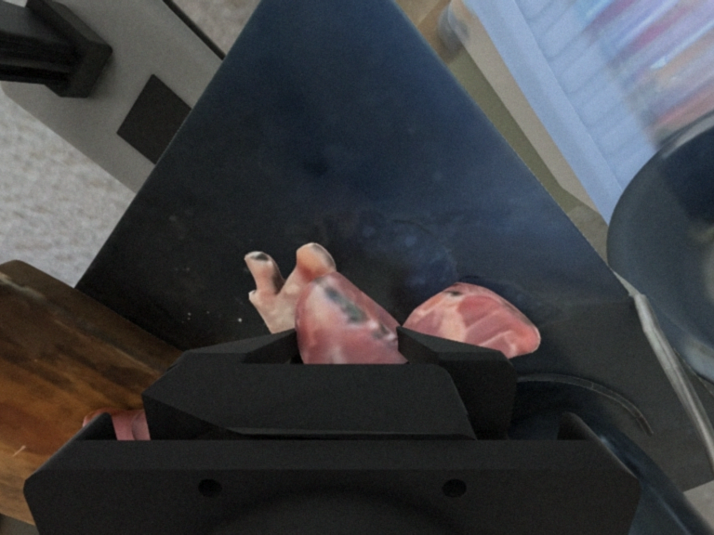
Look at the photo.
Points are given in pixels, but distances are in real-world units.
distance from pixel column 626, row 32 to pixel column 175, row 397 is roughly 62.6 cm
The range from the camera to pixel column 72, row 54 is 68.9 cm.
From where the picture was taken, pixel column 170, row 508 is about 5.2 cm away.
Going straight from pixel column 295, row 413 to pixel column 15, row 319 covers 28.1 cm.
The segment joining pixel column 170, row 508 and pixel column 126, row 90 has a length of 107.2 cm.
